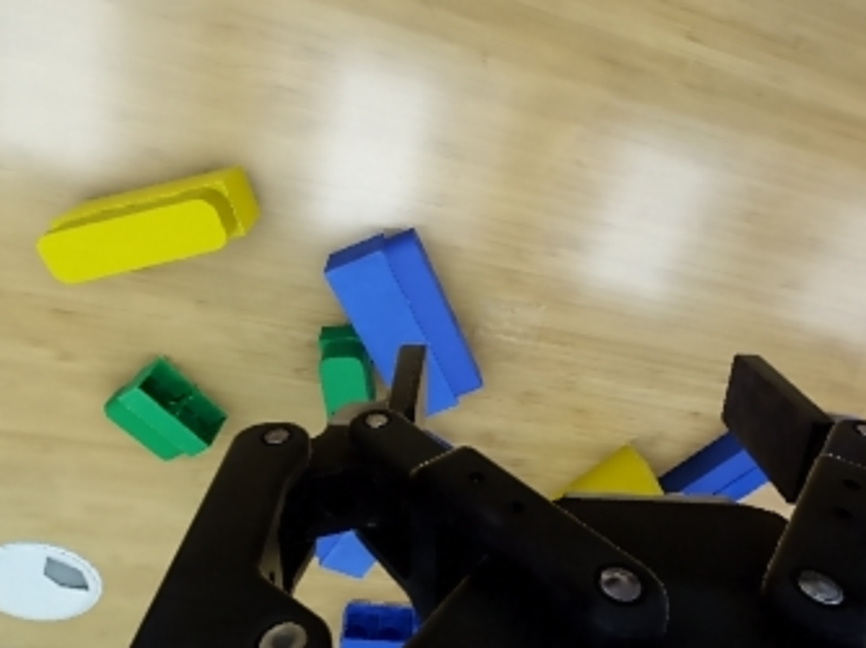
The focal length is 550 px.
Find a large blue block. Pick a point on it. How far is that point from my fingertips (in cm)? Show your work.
Where the fingertips would meet: pixel (573, 363), depth: about 17.0 cm
Large blue block: pixel (385, 307), depth: about 34.5 cm
Forward = object depth - fingertip depth = 34.5 - 17.0 = 17.5 cm
Right of the fingertips: about -8.6 cm
Down from the fingertips: about -1.4 cm
Straight-line distance = sqrt(forward^2 + right^2 + down^2) = sqrt(17.5^2 + (-8.6)^2 + (-1.4)^2) = 19.5 cm
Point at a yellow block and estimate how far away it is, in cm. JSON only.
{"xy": [164, 231], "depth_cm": 28.1}
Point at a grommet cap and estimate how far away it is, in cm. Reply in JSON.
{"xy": [11, 576], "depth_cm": 44.4}
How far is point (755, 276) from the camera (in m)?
0.41
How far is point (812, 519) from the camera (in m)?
0.08
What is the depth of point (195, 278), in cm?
35.5
